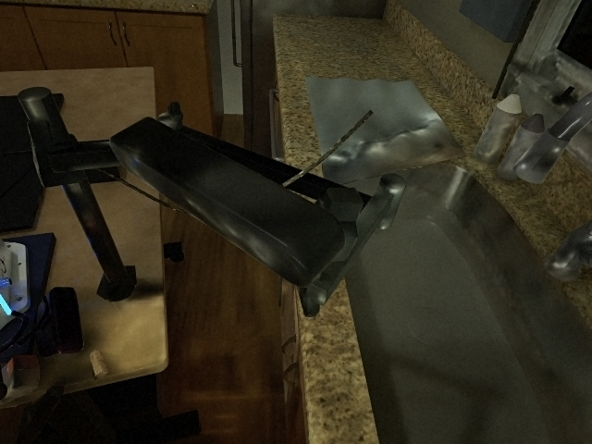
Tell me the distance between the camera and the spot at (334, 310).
0.591 m

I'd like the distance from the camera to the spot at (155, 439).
1.164 m

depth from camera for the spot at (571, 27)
0.831 m

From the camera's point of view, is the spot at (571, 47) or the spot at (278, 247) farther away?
the spot at (571, 47)

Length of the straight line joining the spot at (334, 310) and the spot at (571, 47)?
0.803 m

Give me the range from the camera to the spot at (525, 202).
0.839 m

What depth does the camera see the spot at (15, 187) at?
0.811 m

